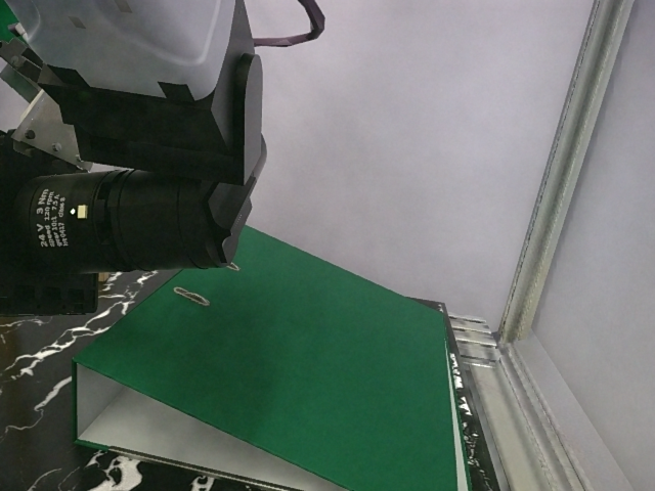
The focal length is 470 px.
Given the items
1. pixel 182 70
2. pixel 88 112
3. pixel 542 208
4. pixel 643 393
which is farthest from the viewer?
pixel 542 208

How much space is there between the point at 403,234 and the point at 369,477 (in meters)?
0.375

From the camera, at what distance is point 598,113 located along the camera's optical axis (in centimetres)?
52.1

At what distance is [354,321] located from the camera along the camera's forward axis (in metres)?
0.486

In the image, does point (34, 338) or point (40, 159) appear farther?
point (34, 338)

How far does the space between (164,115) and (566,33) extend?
530mm

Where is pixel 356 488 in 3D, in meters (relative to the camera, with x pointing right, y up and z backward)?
(0.019, -0.155, -0.300)

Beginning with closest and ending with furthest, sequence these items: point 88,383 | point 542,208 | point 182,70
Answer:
point 182,70
point 88,383
point 542,208

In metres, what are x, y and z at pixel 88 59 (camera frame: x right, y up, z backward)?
(-0.080, 0.062, -0.157)

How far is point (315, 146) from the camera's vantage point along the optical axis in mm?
609

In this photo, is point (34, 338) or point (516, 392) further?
point (516, 392)

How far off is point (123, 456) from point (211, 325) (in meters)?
0.112

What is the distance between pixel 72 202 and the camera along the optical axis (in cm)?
24.1

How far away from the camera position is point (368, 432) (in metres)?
0.350

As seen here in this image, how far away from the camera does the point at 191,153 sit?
229 millimetres

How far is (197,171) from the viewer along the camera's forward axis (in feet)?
0.726

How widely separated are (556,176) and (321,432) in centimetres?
40.5

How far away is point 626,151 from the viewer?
0.473m

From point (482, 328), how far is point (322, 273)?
22.2cm

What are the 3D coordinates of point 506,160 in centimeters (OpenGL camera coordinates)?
(22.6, 10.8, -59.5)

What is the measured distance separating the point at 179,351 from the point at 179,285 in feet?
0.290

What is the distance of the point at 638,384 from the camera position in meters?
0.400

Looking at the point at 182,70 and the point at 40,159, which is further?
the point at 40,159
